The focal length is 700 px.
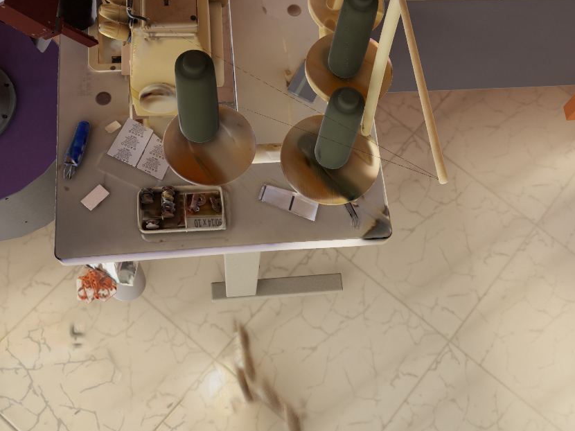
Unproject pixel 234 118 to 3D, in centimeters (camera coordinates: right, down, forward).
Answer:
(-7.4, -13.6, 97.6)

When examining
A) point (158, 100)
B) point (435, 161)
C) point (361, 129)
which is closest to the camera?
point (435, 161)

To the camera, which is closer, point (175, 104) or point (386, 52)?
point (386, 52)

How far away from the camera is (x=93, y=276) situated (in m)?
1.521

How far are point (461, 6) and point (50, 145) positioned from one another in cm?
101.3

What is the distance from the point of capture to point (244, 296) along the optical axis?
1890 millimetres

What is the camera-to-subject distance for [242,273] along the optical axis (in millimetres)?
1666

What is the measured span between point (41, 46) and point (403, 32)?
747mm

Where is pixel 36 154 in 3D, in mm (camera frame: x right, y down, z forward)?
(-609, -147, 1699)

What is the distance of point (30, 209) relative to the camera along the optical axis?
1.772m

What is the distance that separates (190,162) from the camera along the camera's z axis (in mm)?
951

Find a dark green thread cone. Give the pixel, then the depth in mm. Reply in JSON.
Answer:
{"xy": [195, 68], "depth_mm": 805}

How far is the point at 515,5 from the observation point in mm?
1411

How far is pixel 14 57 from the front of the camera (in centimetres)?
178.3

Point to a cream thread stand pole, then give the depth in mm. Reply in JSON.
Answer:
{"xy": [368, 120], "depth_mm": 956}

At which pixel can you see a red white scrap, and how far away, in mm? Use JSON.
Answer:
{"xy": [88, 278], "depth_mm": 1521}

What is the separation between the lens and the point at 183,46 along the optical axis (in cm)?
105.7

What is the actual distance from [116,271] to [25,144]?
1.434 feet

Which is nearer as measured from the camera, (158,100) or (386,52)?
(386,52)

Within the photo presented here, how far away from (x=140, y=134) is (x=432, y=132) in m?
0.689

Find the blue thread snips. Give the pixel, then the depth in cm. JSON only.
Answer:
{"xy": [73, 159], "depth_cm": 116.1}
